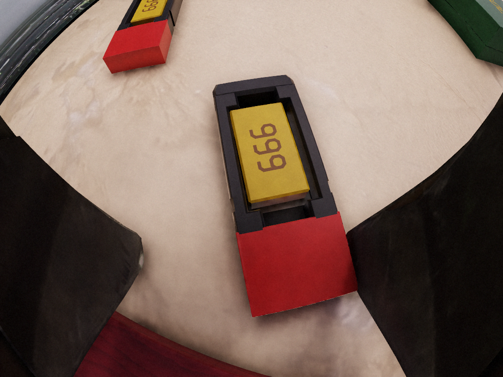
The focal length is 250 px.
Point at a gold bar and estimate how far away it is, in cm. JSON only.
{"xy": [269, 138], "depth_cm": 9.4}
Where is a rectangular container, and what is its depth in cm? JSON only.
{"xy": [124, 50], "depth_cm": 11.5}
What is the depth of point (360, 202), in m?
0.10
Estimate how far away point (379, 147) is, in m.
0.11
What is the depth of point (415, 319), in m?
0.04
